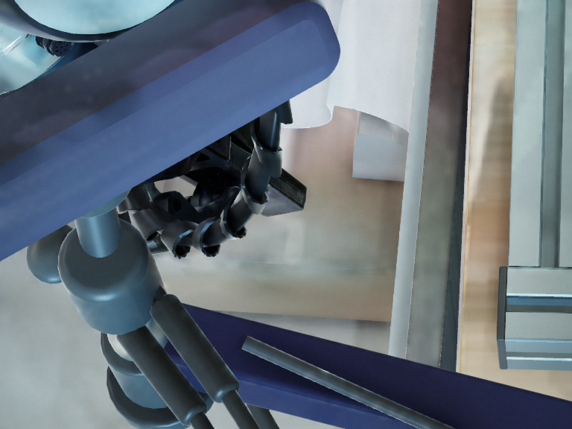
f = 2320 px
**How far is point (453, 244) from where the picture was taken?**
120.1 centimeters

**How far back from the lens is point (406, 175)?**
125.3 centimeters

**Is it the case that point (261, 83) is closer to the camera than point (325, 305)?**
yep

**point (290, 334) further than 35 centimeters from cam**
yep

